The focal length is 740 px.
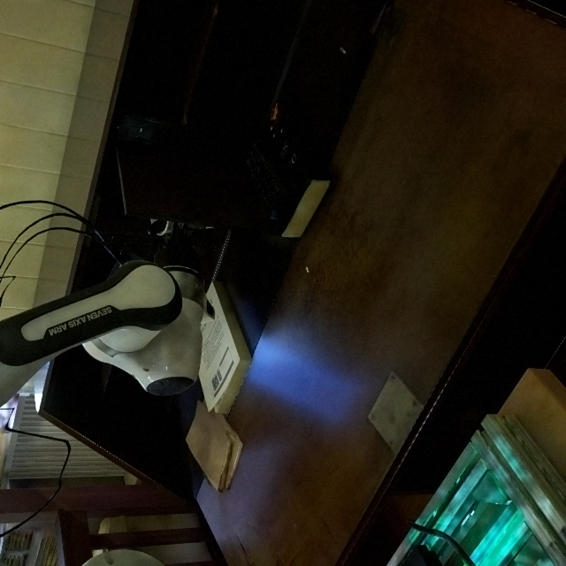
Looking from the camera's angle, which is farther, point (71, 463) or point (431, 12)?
point (71, 463)

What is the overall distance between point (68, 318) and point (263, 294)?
0.35 metres

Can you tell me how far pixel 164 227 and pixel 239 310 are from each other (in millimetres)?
185

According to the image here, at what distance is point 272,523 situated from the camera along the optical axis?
112.9 centimetres

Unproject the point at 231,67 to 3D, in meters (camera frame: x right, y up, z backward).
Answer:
(-0.096, 0.398, -1.364)

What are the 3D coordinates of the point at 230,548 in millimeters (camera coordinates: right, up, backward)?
(-88, -444, -1235)

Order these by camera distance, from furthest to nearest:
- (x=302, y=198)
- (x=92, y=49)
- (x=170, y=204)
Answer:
1. (x=92, y=49)
2. (x=170, y=204)
3. (x=302, y=198)

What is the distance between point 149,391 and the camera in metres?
1.06

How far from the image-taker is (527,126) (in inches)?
29.40

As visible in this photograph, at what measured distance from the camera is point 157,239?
1.29 meters

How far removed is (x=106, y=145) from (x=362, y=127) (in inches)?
16.44

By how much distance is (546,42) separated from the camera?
729 millimetres

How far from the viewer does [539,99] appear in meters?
0.73

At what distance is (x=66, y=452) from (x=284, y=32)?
4.264 feet

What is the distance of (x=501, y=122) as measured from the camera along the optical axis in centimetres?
77.4

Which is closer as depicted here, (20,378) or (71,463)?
(20,378)

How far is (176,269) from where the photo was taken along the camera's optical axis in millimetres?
1128
